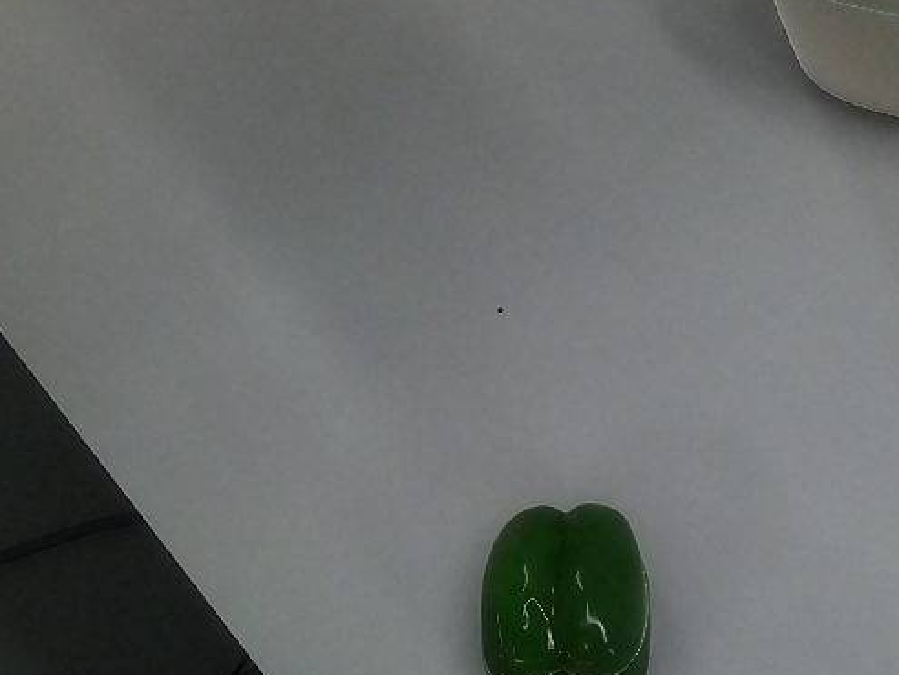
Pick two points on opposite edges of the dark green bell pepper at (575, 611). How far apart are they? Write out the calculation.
Actual size ≈ 7.3 cm
Opposite edges: (480, 611), (651, 611)
Apparent size = 651 − 480 = 171 px
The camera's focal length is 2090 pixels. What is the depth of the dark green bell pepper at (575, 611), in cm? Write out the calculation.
Depth = focal length × actual size ÷ apparent size = 2090 × 7.3 ÷ 171 = 89.2 cm
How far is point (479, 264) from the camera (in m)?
1.004
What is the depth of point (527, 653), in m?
0.880
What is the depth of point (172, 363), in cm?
102.6
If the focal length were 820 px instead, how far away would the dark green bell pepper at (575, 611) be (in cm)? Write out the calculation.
Depth = focal length × actual size ÷ apparent size = 820 × 7.3 ÷ 171 = 35.0 cm
